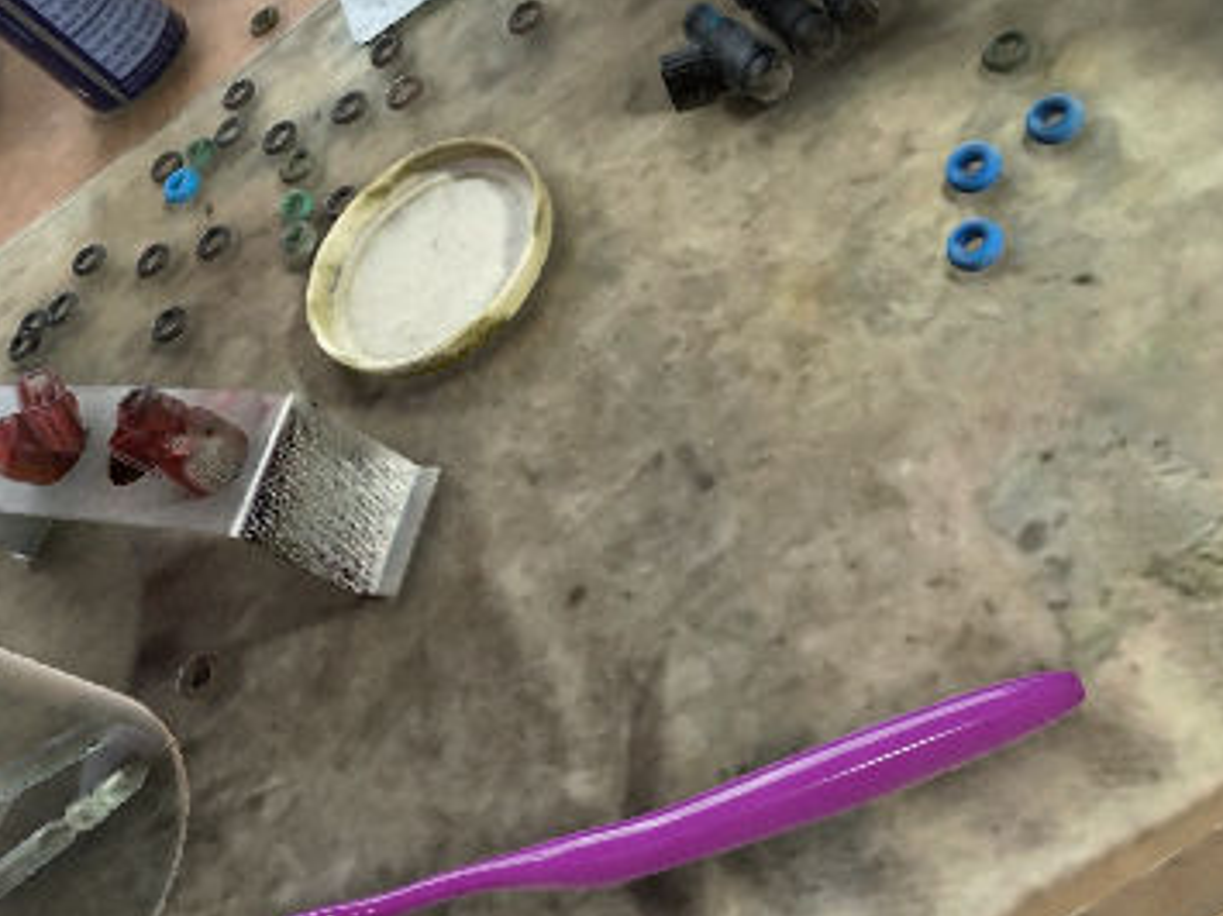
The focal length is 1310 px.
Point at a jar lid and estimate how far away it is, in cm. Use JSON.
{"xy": [380, 308], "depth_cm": 39.3}
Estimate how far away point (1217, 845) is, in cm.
23.4
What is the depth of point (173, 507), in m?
0.324
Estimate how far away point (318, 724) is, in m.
0.331
